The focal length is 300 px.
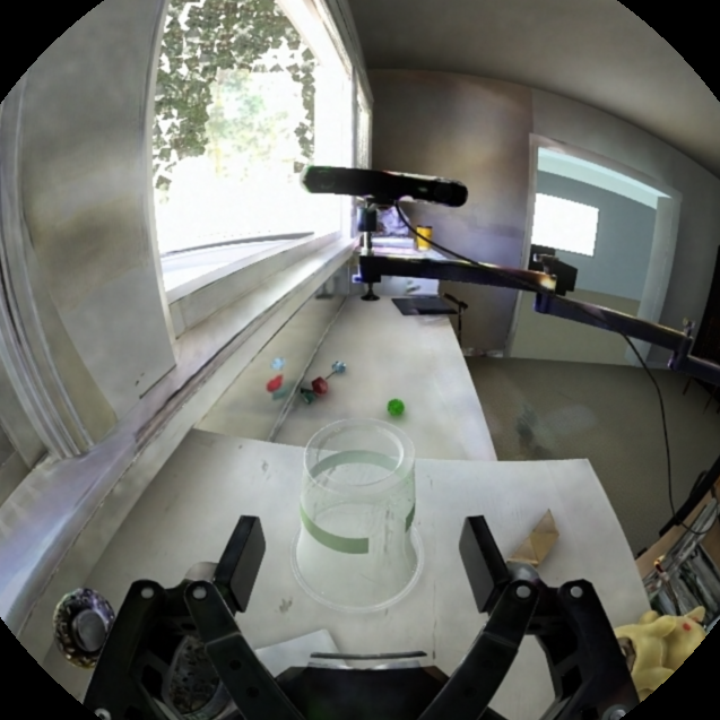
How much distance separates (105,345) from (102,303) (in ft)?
0.109

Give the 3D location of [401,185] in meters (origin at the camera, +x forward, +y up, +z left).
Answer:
(0.267, 0.173, -0.041)

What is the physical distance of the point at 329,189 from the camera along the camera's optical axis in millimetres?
271

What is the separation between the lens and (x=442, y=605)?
15.0 cm

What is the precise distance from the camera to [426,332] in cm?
108.0

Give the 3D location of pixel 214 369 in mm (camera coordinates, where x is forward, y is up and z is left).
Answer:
(299, -10, 155)

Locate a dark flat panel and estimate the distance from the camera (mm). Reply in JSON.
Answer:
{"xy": [404, 304], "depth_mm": 1336}

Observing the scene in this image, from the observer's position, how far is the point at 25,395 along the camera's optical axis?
0.388 ft

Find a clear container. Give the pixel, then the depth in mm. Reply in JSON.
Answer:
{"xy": [345, 569], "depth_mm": 139}

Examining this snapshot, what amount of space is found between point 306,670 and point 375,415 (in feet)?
2.058

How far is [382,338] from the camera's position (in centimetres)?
103.5

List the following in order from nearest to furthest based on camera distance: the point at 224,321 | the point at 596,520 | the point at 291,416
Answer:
the point at 596,520, the point at 224,321, the point at 291,416

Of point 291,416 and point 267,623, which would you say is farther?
point 291,416

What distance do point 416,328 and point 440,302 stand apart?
0.343 metres

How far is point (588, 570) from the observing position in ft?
0.490

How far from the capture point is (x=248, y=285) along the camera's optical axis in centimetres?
52.3

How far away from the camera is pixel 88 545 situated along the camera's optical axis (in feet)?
0.454

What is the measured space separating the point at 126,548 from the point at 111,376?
0.143 meters

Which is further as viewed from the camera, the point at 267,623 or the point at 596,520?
the point at 596,520
